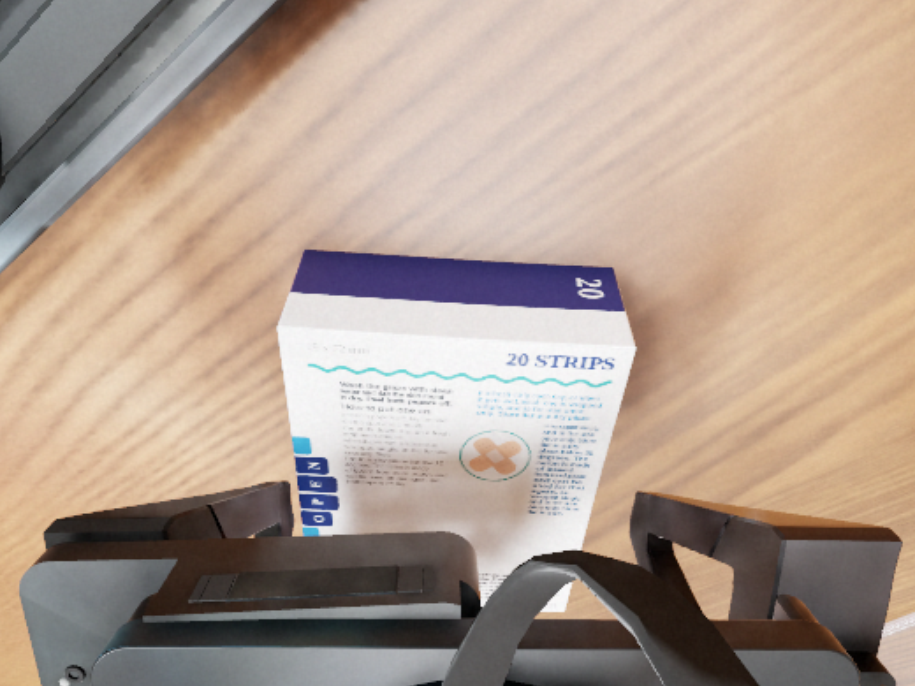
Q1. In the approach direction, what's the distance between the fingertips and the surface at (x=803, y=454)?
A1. 35 mm

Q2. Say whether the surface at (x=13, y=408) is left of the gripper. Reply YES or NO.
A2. YES

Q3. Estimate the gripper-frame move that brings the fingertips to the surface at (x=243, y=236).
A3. Left 56 mm; up 72 mm; forward 10 mm

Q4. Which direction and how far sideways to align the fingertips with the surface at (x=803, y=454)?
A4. Right 109 mm

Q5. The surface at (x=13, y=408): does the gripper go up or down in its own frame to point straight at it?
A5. Up

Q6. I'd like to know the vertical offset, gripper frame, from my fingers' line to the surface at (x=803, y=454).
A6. Up 1 mm

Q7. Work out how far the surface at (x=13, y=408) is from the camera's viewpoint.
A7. 227 mm

